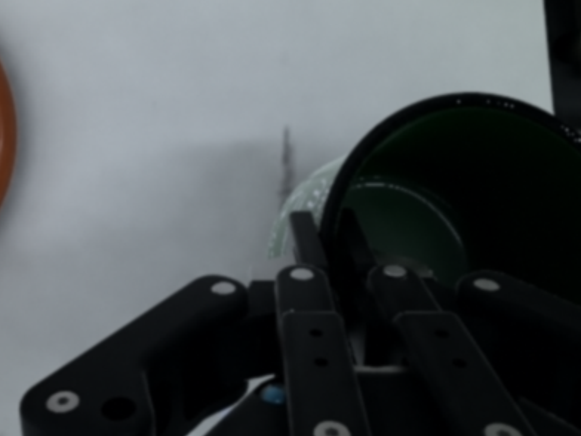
What's the z-distance of point (540, 70) from the camera?
13.3 inches

How much distance separates the camera from point (6, 152)?
11.3 inches

Relative to the camera, is point (448, 190) nearer than point (314, 338)? Return a boolean.
false

Say the depth of point (476, 157).
9.7 inches

So is point (417, 106) further from the camera than 20 inches, would you say? Return a boolean.
false

dist point (314, 338) to point (6, 152)?
8.0 inches

Looking at this photo, what's the depth of point (57, 193)?
12.1 inches

